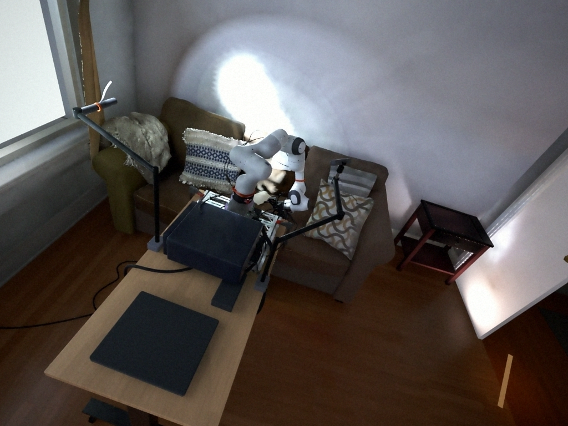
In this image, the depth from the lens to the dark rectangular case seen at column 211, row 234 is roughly 4 ft.
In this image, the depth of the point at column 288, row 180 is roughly 8 ft.
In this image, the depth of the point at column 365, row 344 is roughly 7 ft.
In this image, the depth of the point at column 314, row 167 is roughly 8 ft.
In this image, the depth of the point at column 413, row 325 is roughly 8 ft.
